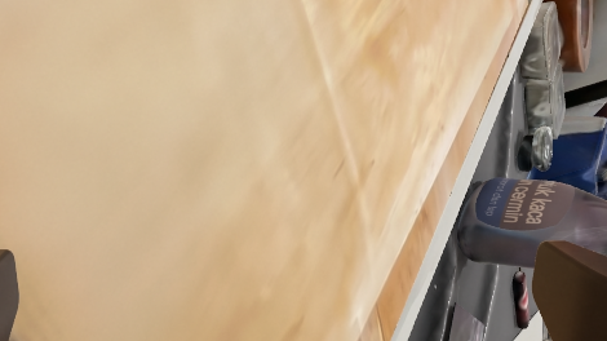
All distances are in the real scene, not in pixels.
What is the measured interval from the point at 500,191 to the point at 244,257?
0.368 m

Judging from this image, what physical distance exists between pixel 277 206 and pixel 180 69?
0.076 meters

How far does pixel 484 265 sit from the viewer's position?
0.630 m

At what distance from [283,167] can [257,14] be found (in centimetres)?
6.0

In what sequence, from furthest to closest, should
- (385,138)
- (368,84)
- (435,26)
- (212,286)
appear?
(435,26)
(385,138)
(368,84)
(212,286)

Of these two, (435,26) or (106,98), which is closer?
(106,98)

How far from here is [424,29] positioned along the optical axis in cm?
39.3

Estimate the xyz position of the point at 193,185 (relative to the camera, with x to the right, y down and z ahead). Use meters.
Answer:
(-0.035, 0.005, 0.209)

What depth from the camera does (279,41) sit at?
0.821ft

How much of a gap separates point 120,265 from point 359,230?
162 mm

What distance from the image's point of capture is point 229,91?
0.223 m

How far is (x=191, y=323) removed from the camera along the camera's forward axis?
21.3 cm

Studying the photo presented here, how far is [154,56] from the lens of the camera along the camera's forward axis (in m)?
0.190

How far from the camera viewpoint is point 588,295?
0.100 meters

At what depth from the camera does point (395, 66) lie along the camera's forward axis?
0.356 metres

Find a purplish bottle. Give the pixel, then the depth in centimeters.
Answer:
(497, 221), 52.8 centimeters

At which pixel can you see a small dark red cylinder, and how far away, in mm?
(518,282), 724 mm

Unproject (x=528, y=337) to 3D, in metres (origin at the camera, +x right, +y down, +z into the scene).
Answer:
(0.266, 0.197, 0.813)

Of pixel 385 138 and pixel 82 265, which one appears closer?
pixel 82 265
